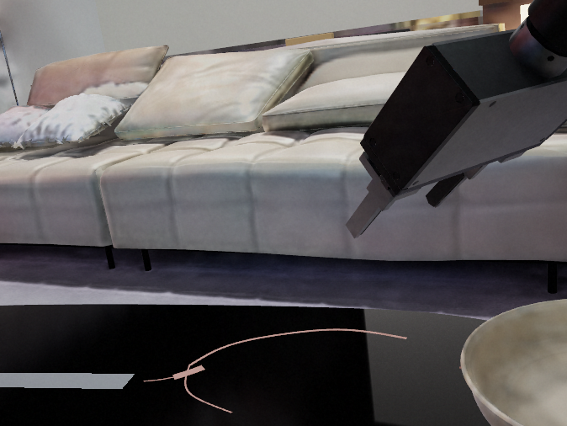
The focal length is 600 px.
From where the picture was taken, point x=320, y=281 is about 1.7 metres away.
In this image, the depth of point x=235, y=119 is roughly 2.2 metres.
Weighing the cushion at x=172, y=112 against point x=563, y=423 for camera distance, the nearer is point x=563, y=423.
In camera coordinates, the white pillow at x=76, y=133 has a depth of 2.2 metres.
